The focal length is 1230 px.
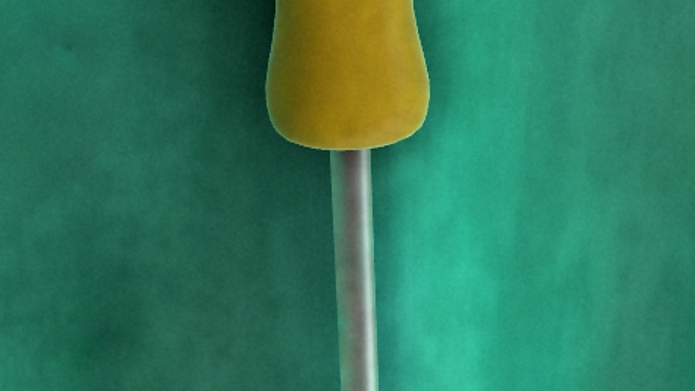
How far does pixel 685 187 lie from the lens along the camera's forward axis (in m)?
0.191

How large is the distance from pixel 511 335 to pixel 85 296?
6.8 cm

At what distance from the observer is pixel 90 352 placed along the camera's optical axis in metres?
0.201

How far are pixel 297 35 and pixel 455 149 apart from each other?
36 mm

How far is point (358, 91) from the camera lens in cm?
16.4

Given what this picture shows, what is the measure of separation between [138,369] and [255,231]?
3.1cm

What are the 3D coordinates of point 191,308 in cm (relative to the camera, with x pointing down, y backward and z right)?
(1.8, -19.9, -2.5)

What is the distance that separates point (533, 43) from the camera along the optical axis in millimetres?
184

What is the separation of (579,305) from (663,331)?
0.015m

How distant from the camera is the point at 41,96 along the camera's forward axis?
191 mm

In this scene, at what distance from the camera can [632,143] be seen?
189 millimetres

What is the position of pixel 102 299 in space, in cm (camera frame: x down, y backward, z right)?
(1.7, -19.9, -3.9)

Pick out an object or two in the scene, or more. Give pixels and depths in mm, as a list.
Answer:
- yellow handled screwdriver [370, 81]: 164 mm

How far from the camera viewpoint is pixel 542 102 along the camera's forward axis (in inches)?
7.33

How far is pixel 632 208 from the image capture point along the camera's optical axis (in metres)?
0.191
